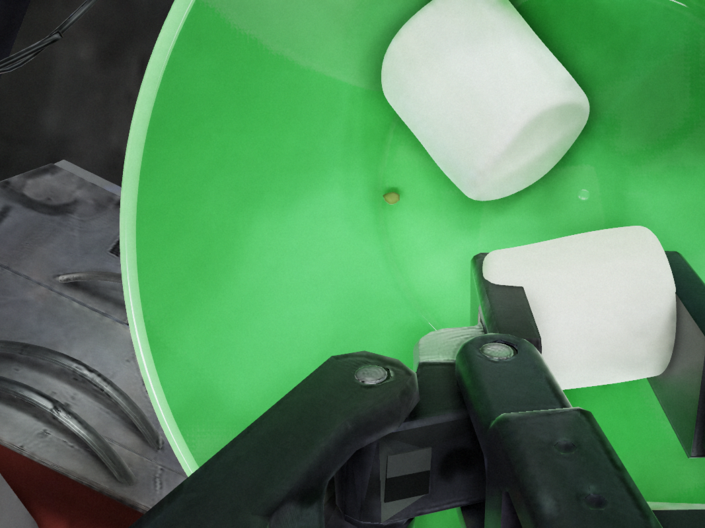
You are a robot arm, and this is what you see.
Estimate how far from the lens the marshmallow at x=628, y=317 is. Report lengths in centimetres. 14.6 centimetres
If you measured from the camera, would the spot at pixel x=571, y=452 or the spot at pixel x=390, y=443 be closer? the spot at pixel x=571, y=452
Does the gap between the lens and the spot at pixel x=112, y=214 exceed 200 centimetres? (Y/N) N
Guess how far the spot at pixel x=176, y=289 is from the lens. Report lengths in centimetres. 14.9 centimetres
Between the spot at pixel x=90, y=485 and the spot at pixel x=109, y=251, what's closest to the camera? the spot at pixel x=90, y=485
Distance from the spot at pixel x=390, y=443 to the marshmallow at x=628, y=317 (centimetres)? 5.1 centimetres
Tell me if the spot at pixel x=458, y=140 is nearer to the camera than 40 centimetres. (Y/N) Y
